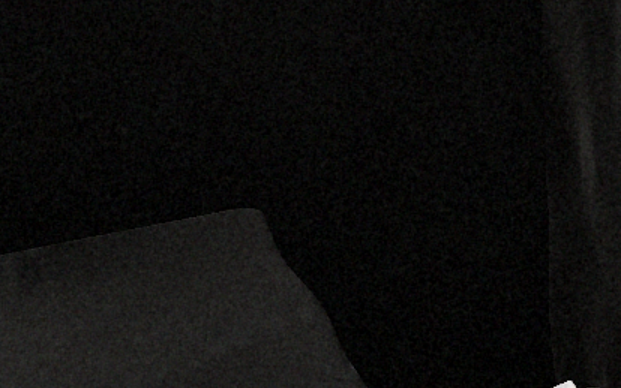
which is nearer, the point at (179, 288) or the point at (237, 387)
the point at (237, 387)
Range to the point at (219, 315)?
852 mm
What's the camera depth reading for the point at (311, 316)?
816 mm
Depth reading at the point at (233, 219)?
1140 mm
From this vantage point, how far off is the point at (186, 225)?
1144 mm
Depth reading at the point at (39, 333)?
877 mm
Judging from the image, how far is the point at (219, 315) from the point at (311, 316)?
97 mm
Roughly how far is the point at (186, 225) from the point at (179, 288) in the actual scene?
218 mm
